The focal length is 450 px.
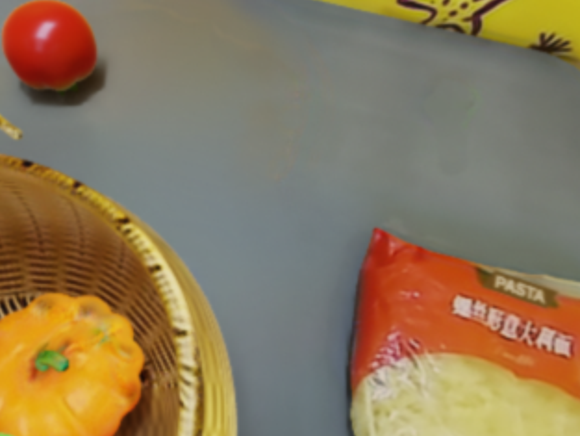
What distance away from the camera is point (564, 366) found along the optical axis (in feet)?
0.956

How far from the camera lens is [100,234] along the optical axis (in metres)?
0.244

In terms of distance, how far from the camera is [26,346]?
19.6 centimetres

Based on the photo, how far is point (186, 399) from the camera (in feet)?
0.452

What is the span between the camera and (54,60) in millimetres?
322

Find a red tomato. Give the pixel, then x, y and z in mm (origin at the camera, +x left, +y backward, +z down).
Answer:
[56, 32], at (178, -319, -136)

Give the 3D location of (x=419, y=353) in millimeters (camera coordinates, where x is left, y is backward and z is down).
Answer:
(-70, -275, 81)

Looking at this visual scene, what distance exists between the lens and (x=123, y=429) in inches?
9.54

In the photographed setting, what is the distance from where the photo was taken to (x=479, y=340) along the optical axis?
283mm

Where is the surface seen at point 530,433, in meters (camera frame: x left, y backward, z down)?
(-0.123, -0.261, 0.118)

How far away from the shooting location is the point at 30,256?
25.5 centimetres

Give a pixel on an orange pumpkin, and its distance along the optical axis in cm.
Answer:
(56, 366), 17.7 cm
